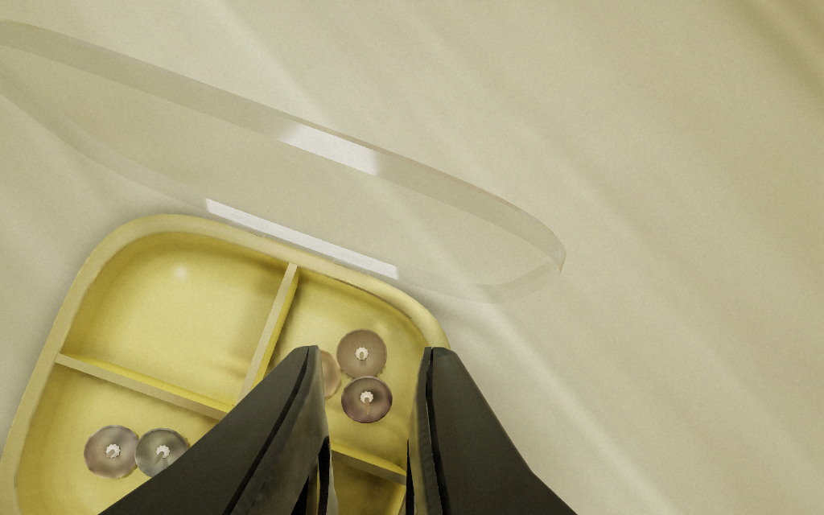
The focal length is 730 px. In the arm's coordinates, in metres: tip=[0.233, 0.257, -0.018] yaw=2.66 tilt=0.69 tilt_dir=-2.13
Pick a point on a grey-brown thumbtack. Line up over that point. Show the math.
Grey-brown thumbtack: at (370, 356)
Going straight down, the gripper lands at: (366, 376)
Offset right in the image ≈ 0.001 m
Offset up in the image ≈ 0.004 m
Image right, in the arm's axes = (cos(yaw), sin(yaw)) = (cos(2.66), sin(2.66)) = (-0.886, 0.463)
Image up, in the arm's axes = (-sin(yaw), cos(yaw)) = (-0.463, -0.886)
Move = offset right · image right + offset up · image up = 0.001 · (-0.886, 0.463) + 0.004 · (-0.463, -0.886) = (-0.003, -0.003) m
Goal = tip + move = (0.233, 0.257) + (-0.003, -0.003) = (0.230, 0.254) m
Length of the move = √((-0.003)² + (-0.003)²) = 0.004 m
Already lined up (within 0.02 m)? 0.004 < 0.02, so yes
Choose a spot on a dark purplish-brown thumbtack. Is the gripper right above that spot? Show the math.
Dark purplish-brown thumbtack: at (365, 396)
Going straight down, the gripper lands at: (366, 376)
Offset right in the image ≈ 0.000 m
Offset up in the image ≈ -0.004 m
Image right, in the arm's axes = (cos(yaw), sin(yaw)) = (cos(2.66), sin(2.66)) = (-0.886, 0.463)
Image up, in the arm's axes = (-sin(yaw), cos(yaw)) = (-0.463, -0.886)
Move = offset right · image right + offset up · image up = 0.000 · (-0.886, 0.463) + (-0.004) · (-0.463, -0.886) = (0.002, 0.004) m
Goal = tip + move = (0.233, 0.257) + (0.002, 0.004) = (0.235, 0.261) m
Length of the move = √(0.002² + 0.004²) = 0.004 m
Lined up (within 0.02 m)? 0.004 < 0.02, so yes
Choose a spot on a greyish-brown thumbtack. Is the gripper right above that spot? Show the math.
Greyish-brown thumbtack: at (117, 450)
Going straight down, the gripper lands at: (366, 376)
Offset right in the image ≈ -0.049 m
Offset up in the image ≈ -0.014 m
Image right, in the arm's axes = (cos(yaw), sin(yaw)) = (cos(2.66), sin(2.66)) = (-0.886, 0.463)
Image up, in the arm's axes = (-sin(yaw), cos(yaw)) = (-0.463, -0.886)
Move = offset right · image right + offset up · image up = -0.049 · (-0.886, 0.463) + (-0.014) · (-0.463, -0.886) = (0.050, -0.010) m
Goal = tip + move = (0.233, 0.257) + (0.050, -0.010) = (0.283, 0.247) m
Length of the move = √(0.050² + (-0.010)²) = 0.051 m
Lined up (within 0.02 m)? 0.051 ≥ 0.02, so no
